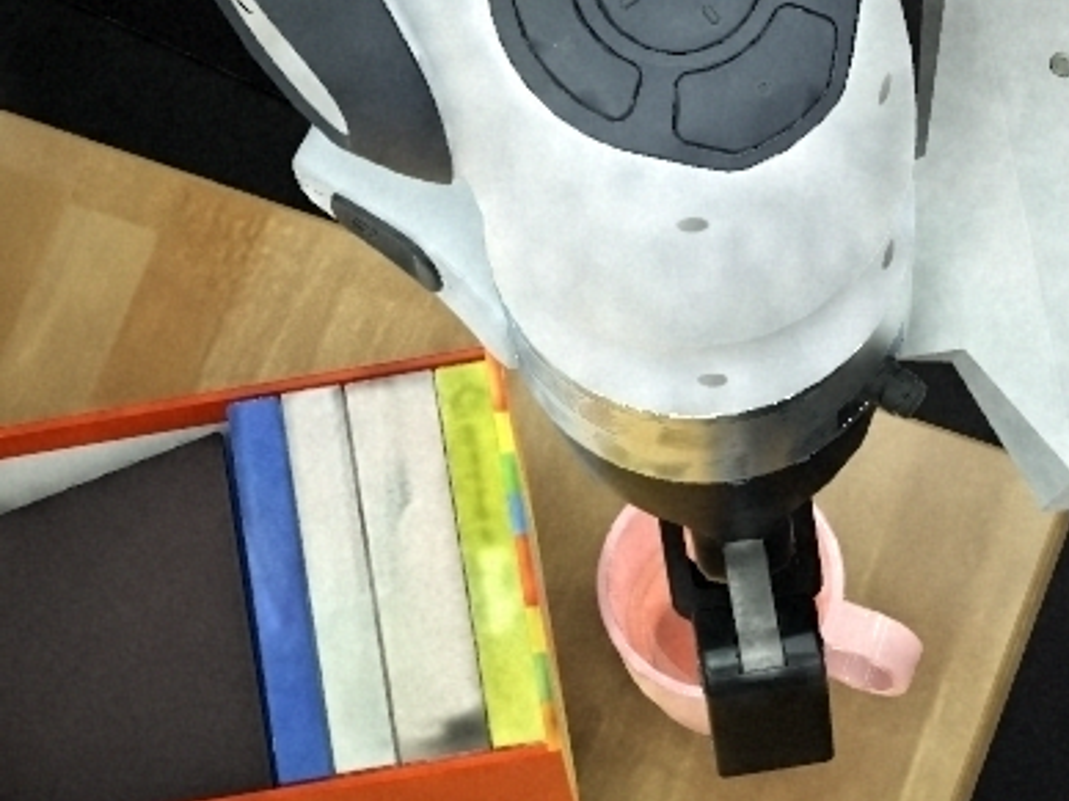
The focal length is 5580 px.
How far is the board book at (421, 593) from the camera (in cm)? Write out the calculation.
Actual size ~ 9.9 cm
Opposite edges: (388, 377), (447, 759)
Apparent size = sqrt((447 - 388)**2 + (759 - 377)**2) = 387 px
Distance = focal length * actual size / apparent size = 5580 * 9.9 / 387 = 142.7 cm
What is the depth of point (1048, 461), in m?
1.17
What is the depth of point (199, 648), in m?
1.40
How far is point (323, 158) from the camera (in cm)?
116.9
